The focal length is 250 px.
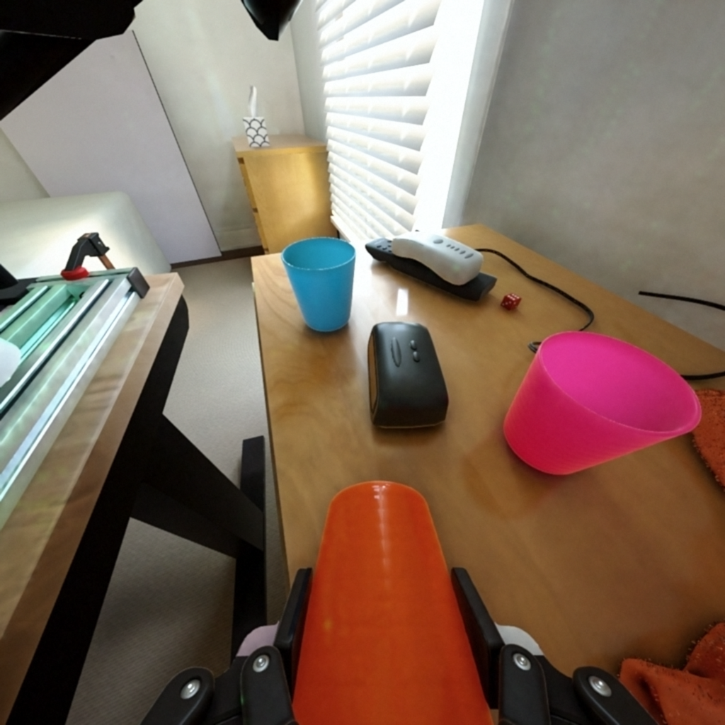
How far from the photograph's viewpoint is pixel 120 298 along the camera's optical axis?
14.43 inches

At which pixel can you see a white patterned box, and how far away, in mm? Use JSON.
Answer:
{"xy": [258, 135], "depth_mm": 1355}

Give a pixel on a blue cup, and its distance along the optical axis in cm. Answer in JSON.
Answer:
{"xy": [313, 272], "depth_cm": 23.3}

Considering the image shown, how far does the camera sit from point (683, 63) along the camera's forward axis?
27.9 cm

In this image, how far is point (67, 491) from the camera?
21.3 centimetres

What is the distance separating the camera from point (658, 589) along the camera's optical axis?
5.79 inches

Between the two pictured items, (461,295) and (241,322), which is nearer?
(461,295)

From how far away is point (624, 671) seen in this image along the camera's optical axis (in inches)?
4.71

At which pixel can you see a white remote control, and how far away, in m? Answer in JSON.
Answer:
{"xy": [420, 248], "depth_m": 0.339}

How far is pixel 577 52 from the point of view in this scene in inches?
14.15

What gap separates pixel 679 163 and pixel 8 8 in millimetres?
532

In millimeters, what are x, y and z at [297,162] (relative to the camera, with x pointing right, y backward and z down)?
(-357, -1385, -1092)

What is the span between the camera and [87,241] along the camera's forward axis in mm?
413

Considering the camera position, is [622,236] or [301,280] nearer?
[301,280]

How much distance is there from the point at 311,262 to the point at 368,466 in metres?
0.231

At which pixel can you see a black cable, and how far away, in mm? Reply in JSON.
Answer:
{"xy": [567, 296], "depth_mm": 345}

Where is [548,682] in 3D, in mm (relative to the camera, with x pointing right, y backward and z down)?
(58, -79, 100)

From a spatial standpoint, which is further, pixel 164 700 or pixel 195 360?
pixel 195 360

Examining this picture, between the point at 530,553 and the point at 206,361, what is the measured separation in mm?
1524

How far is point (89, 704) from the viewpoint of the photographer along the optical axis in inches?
23.12

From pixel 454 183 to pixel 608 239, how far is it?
0.396 m

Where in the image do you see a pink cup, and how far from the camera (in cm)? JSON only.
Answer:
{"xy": [607, 387], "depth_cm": 17.9}

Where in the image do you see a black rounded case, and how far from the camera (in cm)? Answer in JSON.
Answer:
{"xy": [420, 383], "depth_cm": 19.8}
